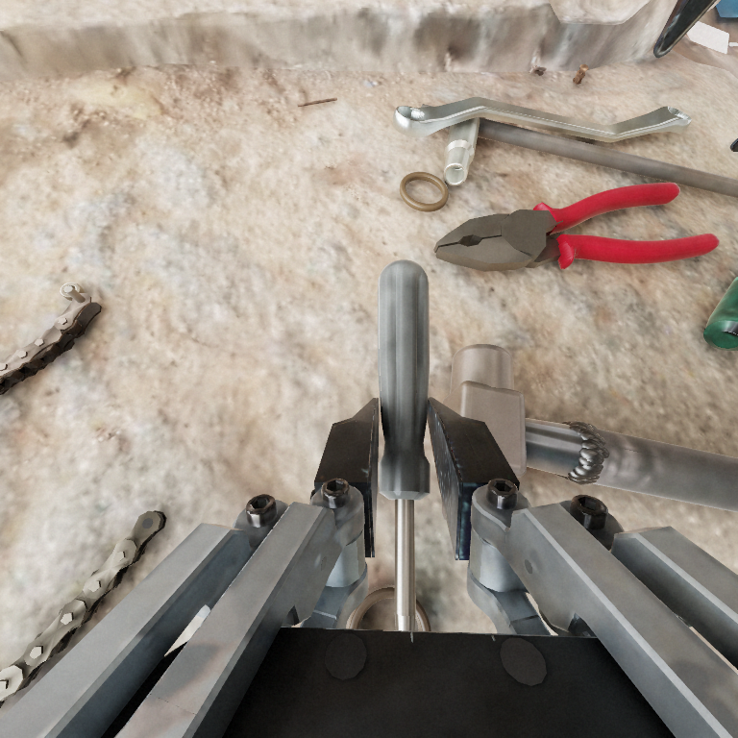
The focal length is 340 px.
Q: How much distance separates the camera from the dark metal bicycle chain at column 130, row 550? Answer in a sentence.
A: The dark metal bicycle chain at column 130, row 550 sits 0.13 m from the camera.
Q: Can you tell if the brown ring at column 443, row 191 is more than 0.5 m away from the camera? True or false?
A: False
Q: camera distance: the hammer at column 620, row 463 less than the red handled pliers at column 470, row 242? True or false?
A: True
